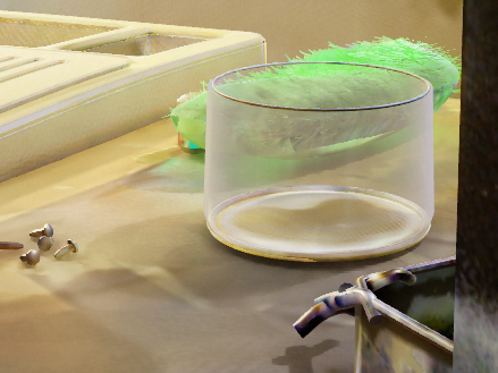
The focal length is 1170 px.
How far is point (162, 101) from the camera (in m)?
0.803
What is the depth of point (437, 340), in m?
0.364
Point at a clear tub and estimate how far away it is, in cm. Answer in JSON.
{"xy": [317, 171], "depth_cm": 52.2}
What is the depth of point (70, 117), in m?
0.711
